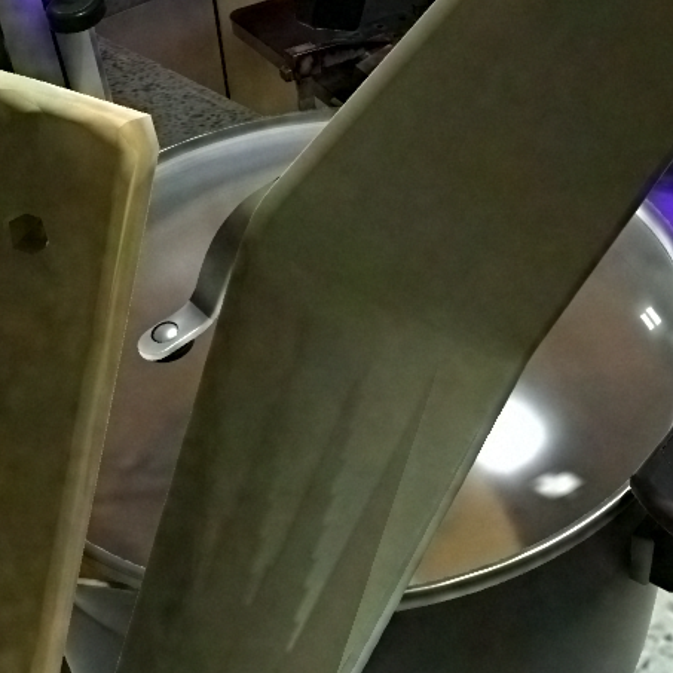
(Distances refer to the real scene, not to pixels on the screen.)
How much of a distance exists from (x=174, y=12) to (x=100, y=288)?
2.906 ft

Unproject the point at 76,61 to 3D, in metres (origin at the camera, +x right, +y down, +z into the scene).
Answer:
(-0.133, -0.142, 0.514)

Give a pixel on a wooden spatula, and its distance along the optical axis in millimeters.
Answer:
(540, 132), 118 millimeters

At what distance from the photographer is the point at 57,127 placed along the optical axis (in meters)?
0.127

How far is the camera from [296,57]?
79.9 centimetres

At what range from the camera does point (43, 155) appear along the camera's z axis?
0.130m

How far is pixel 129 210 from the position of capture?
131 millimetres

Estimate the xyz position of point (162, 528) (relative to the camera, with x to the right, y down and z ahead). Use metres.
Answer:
(-0.023, 0.025, 0.144)

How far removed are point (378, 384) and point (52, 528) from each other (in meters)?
0.054

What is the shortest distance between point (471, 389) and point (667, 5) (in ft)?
0.177

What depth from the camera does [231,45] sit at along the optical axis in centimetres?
102.3

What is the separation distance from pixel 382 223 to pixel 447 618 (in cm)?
15.4

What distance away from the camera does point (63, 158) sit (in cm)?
12.9

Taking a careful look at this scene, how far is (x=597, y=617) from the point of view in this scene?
285 mm

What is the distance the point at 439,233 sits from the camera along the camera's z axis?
12.3 cm
